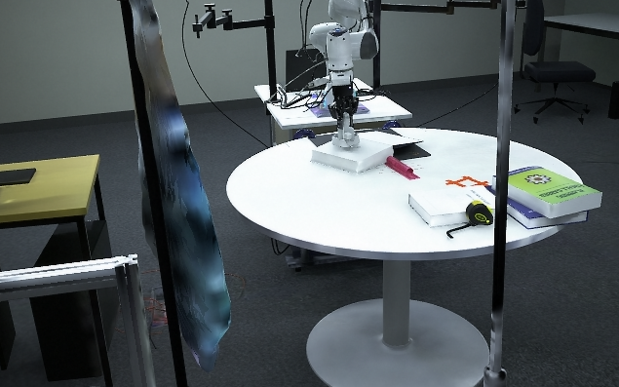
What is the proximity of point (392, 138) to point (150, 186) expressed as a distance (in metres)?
1.665

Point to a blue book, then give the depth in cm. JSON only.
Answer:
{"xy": [518, 214], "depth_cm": 181.9}

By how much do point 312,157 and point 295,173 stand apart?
0.134 m

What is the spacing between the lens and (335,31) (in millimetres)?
2175

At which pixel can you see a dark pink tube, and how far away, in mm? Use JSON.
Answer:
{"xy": [391, 159], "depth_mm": 2298}

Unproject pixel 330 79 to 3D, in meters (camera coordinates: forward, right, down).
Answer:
(2.224, 0.075, -0.401)

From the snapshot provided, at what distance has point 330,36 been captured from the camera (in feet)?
7.115

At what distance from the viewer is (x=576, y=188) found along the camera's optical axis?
1812 millimetres

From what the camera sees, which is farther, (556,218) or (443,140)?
(443,140)

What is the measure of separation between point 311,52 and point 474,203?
1.753 metres

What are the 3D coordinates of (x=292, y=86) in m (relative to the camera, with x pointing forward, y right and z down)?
(3.386, -0.089, -0.575)

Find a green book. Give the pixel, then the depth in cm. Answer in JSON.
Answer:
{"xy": [546, 194], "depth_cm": 179.5}

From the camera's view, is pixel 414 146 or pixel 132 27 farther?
pixel 414 146

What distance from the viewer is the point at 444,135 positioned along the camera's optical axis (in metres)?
2.628

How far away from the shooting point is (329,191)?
2.097 meters

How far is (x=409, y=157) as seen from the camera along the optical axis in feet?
7.819

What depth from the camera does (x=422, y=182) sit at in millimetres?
2139

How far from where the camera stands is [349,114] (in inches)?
91.24

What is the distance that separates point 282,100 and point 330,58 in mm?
1023

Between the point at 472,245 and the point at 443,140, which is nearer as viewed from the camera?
the point at 472,245
